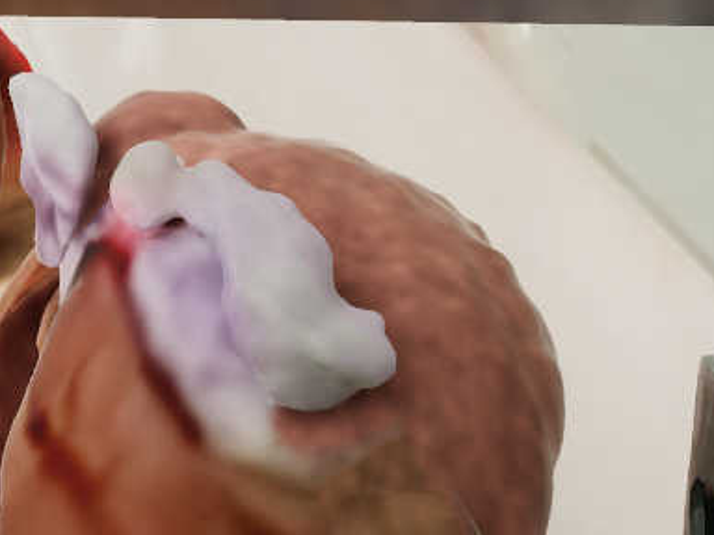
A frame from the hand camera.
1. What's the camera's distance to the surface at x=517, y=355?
12.8 cm
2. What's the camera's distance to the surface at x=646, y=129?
36.4 cm
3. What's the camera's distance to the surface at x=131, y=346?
12.4 cm
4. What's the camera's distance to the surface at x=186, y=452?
12.0 cm
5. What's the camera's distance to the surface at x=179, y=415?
12.0 cm
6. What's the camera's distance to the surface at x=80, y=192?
13.1 cm
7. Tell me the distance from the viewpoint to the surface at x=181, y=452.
12.0 cm
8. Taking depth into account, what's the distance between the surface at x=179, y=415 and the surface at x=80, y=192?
2.4 cm
